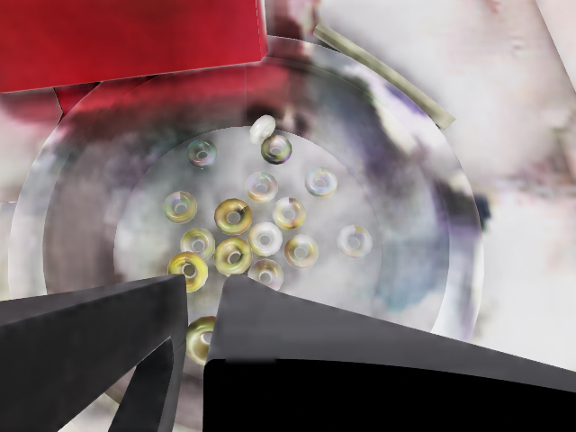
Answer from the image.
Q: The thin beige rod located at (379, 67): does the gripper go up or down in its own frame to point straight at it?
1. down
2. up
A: 2
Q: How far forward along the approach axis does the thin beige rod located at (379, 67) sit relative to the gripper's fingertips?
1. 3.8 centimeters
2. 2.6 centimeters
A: 1
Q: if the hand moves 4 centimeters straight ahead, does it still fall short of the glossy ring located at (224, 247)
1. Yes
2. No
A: 2
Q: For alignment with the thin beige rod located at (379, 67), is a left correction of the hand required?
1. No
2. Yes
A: 1
